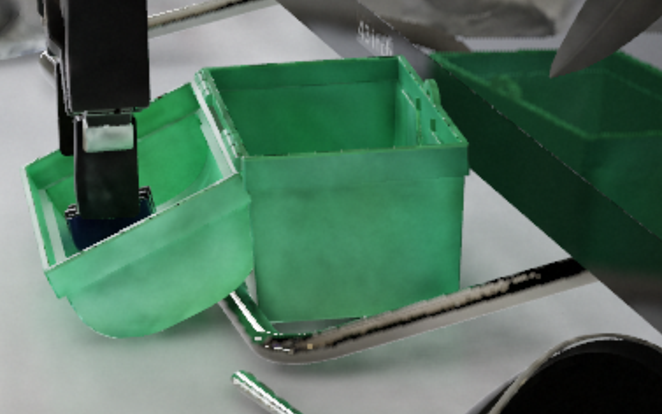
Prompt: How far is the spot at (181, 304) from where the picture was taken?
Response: The spot at (181, 304) sits 116.7 centimetres from the camera.

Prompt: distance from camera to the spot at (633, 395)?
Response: The spot at (633, 395) lies at roughly 92.4 centimetres from the camera.

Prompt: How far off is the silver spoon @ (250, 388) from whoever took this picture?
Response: The z-distance from the camera to the silver spoon @ (250, 388) is 109.3 centimetres.

